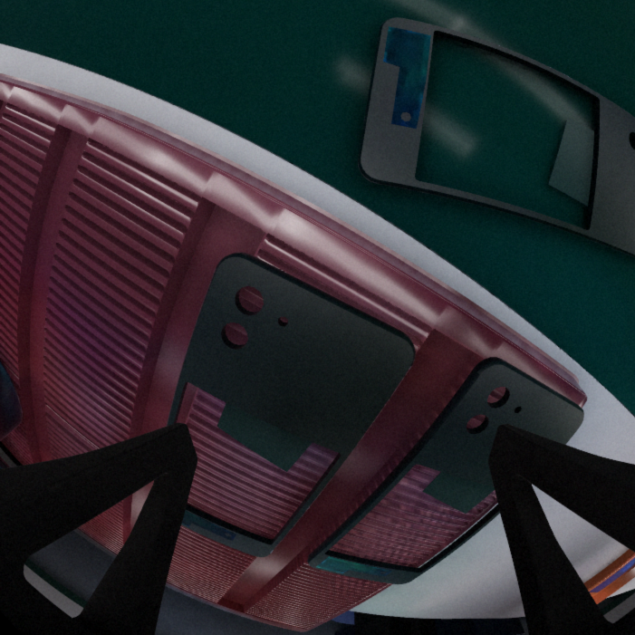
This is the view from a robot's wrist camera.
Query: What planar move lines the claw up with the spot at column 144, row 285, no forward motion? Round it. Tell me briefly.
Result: Go 0.08 m left and 0.04 m up.
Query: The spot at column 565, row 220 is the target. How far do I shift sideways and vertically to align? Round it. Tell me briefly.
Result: Slide 0.10 m right and 0.06 m up.
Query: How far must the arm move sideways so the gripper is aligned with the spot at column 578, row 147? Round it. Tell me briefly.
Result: Roughly 0.11 m right for the spot at column 578, row 147.
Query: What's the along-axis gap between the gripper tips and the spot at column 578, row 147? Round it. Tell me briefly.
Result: 0.06 m in the pointing direction.
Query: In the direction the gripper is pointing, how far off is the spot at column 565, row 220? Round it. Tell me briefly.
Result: About 0.06 m along the axis.
